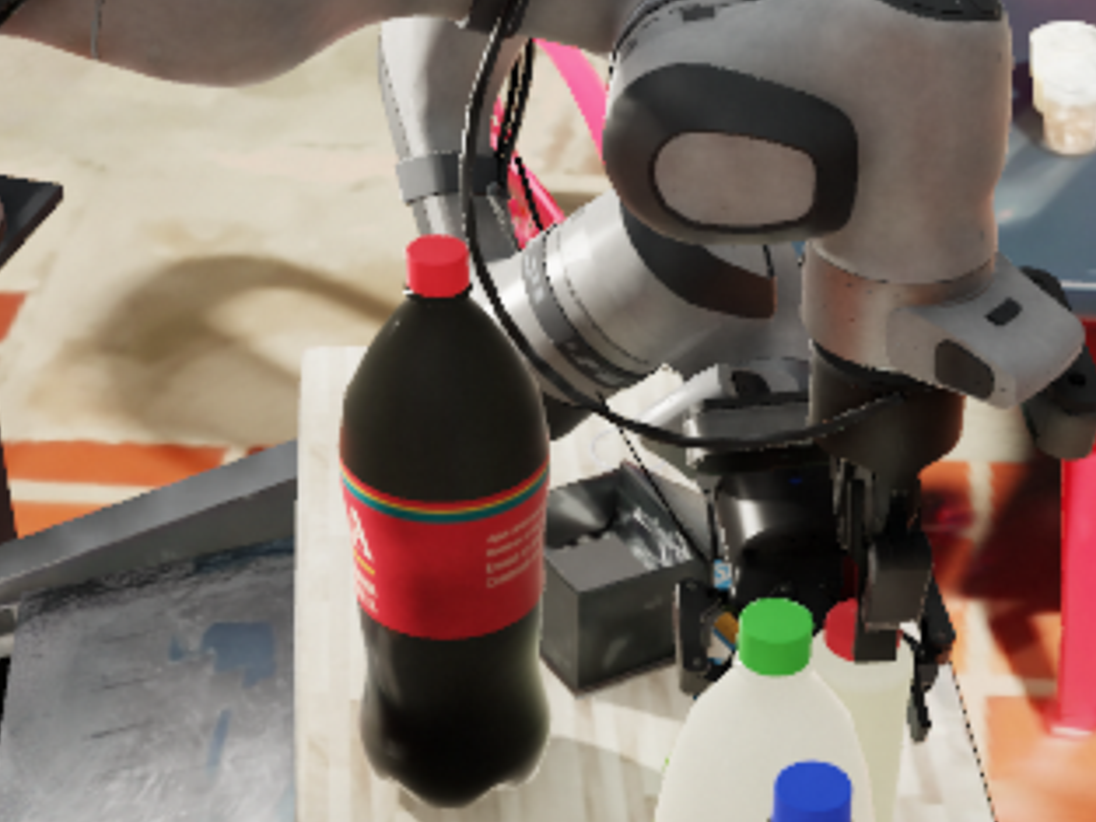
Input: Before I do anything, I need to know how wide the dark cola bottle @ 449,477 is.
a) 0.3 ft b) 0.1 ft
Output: a)
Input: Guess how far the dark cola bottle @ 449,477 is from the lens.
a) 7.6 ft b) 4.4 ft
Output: b)
